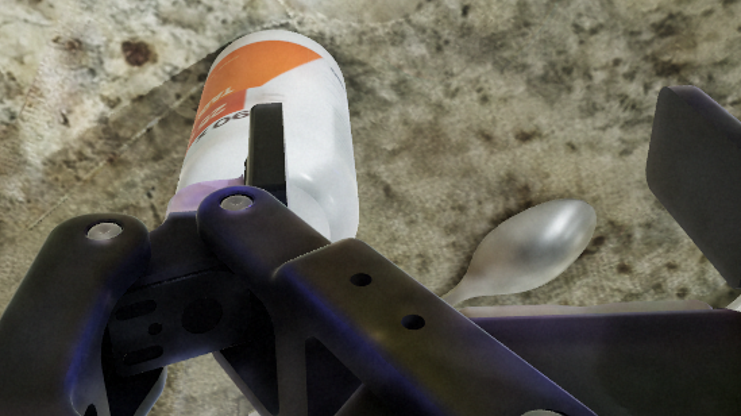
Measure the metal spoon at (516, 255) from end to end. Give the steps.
Physical size ≈ 6.1 cm
Edge pixels: (454, 286), (596, 216)
Apparent size = √((596 - 454)² + (286 - 216)²) = 158 px
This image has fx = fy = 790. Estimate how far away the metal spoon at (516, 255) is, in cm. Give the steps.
Distance = focal length · physical size / apparent size = 790 · 6.1 / 158 = 30.5 cm
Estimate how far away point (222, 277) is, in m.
0.11
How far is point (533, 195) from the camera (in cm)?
30.3
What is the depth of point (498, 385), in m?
0.07
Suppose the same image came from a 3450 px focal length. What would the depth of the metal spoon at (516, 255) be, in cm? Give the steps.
Distance = focal length · physical size / apparent size = 3450 · 6.1 / 158 = 133.2 cm
